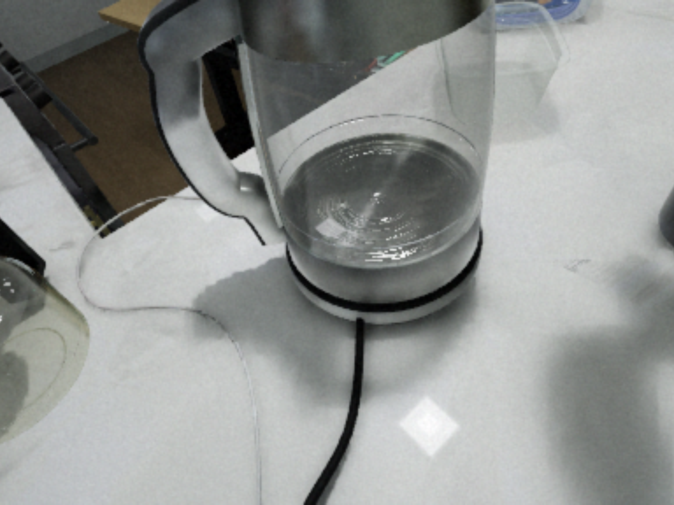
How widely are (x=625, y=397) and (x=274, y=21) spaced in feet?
0.933

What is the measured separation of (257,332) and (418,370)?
123 millimetres

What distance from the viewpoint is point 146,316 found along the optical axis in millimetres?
352

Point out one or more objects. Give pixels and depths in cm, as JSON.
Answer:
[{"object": "glass kettle", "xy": [351, 214], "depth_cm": 24.3}]

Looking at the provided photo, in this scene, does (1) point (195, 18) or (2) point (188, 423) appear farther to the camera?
(2) point (188, 423)

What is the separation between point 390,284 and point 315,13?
0.560 ft

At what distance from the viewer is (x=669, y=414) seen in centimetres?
25.9

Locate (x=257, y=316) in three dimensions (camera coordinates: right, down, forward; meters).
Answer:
(-0.064, 0.051, 0.338)

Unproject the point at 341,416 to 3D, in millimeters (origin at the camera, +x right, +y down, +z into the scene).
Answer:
(2, 107, 279)

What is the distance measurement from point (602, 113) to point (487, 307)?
268 millimetres

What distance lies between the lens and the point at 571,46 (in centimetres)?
53.5

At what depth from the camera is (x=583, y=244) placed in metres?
0.344

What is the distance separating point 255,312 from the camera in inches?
13.40

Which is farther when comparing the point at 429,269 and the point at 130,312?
the point at 130,312

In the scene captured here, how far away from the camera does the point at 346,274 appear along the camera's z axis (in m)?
0.286

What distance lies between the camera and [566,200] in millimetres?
376

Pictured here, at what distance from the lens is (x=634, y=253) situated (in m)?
0.333

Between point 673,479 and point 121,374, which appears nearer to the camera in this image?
point 673,479
